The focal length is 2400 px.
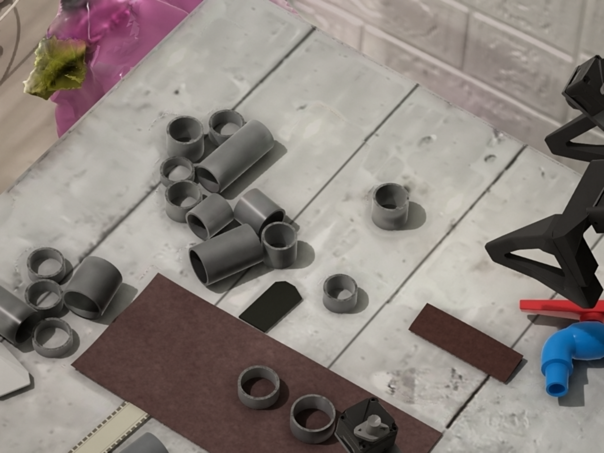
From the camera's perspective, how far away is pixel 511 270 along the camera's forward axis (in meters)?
1.656

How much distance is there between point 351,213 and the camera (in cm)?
168.3

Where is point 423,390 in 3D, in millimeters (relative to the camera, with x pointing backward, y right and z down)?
(-1593, 81, 109)

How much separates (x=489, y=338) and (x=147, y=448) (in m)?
0.249

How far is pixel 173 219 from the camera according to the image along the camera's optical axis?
5.489ft

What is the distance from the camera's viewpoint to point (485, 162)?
171.4 centimetres

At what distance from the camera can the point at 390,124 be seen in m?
1.734

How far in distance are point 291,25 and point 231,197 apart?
0.557ft

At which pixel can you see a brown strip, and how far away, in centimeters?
[488, 353], 160.6 centimeters

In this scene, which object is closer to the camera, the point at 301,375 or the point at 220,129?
the point at 301,375

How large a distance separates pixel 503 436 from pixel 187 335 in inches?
8.76

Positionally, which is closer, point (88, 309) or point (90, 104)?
point (88, 309)

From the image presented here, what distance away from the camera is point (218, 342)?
161.1 centimetres

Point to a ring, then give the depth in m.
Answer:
(330,305), 1.625 m

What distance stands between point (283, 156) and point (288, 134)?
21 mm

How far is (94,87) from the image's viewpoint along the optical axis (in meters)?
1.974

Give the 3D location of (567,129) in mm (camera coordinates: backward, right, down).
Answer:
(-1595, 176, -64)

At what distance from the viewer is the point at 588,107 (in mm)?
1475

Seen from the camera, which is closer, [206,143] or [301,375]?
[301,375]
